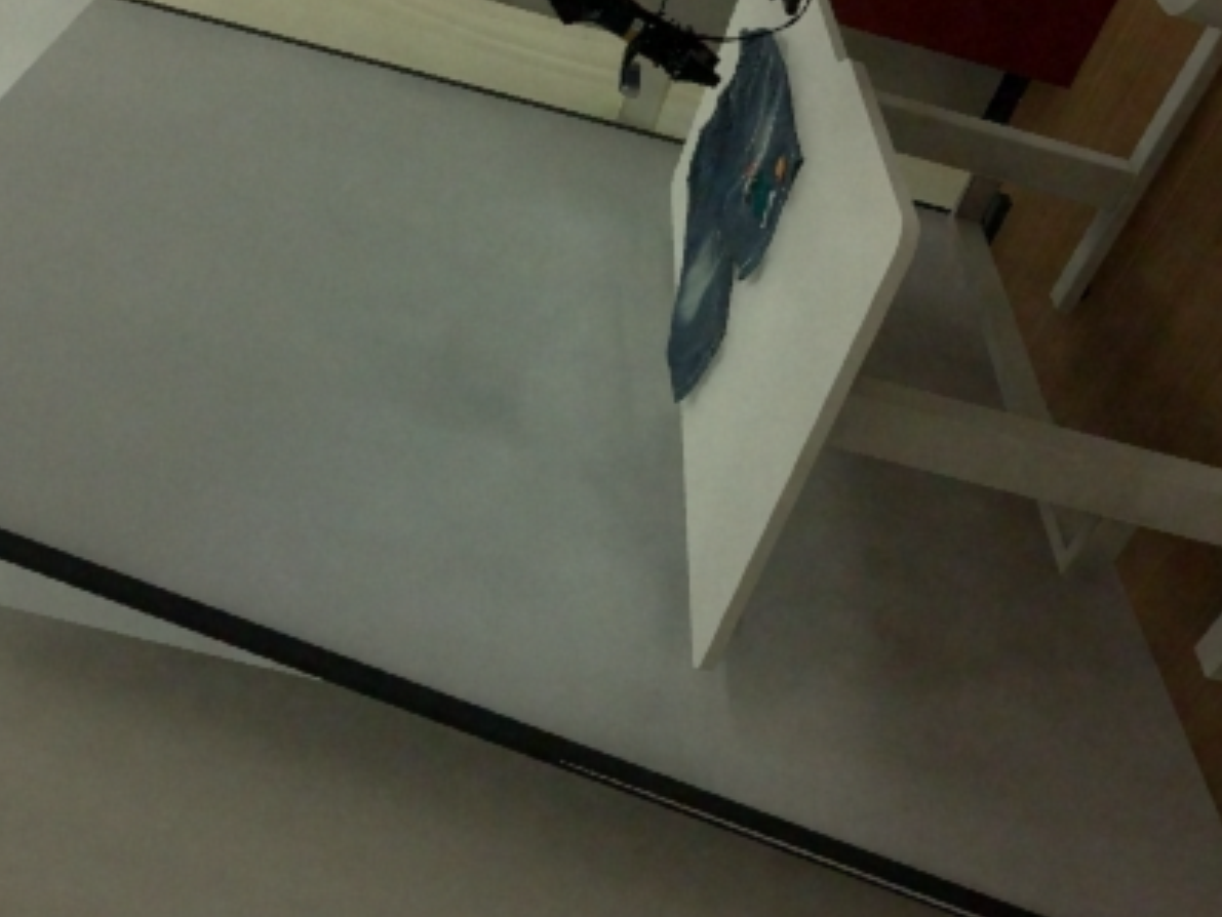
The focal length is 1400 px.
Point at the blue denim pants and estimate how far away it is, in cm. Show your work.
Pixel: (749, 136)
Endpoints: (667, 356), (784, 63)
Size in pixels = √((784 - 667)² + (356 - 63)²) = 315 px
Real size ≈ 44.6 cm
Distance from the camera = focal length · real size / size in pixels = 1400 · 44.6 / 315 = 198.2 cm
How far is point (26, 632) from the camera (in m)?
1.609
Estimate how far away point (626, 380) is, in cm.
211.7
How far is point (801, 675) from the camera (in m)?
1.695
